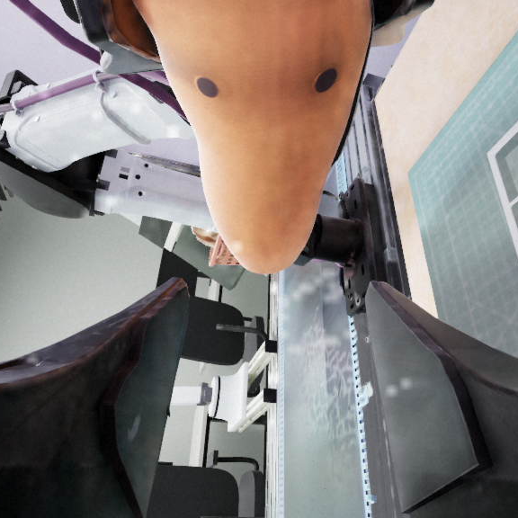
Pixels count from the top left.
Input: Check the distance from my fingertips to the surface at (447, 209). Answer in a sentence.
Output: The gap from the gripper tips to the surface at (447, 209) is around 33.3 cm.
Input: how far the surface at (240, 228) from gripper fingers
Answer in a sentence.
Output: From the fingertips, the distance to the surface at (240, 228) comes to 2.0 cm.
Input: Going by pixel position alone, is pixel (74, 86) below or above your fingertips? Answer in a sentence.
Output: Pixel (74, 86) appears above the fingertips in the image.
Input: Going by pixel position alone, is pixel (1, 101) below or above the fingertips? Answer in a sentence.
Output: In the image, pixel (1, 101) is above the fingertips.
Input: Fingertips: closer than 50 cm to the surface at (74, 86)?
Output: Yes
